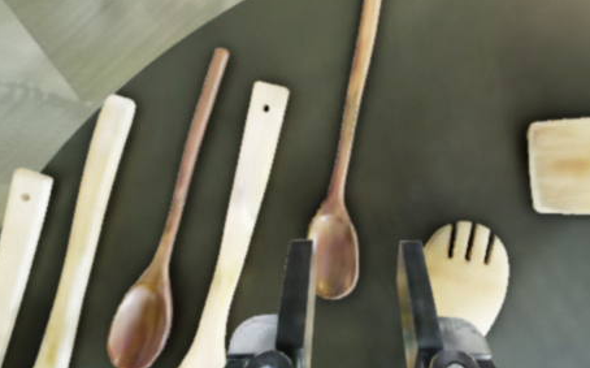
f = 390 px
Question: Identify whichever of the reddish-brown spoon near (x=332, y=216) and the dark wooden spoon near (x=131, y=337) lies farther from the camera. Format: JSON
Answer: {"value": "dark wooden spoon"}

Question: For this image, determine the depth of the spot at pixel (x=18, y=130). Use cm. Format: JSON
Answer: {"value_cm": 123}

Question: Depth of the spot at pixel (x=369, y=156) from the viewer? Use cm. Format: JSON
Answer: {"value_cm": 26}

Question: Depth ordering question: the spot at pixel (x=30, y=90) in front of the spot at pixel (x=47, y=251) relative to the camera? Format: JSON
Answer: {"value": false}

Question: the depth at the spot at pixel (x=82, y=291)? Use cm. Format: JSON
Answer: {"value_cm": 32}

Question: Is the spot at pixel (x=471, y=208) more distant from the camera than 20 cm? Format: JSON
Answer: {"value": true}

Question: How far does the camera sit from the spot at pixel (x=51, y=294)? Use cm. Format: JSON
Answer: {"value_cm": 33}

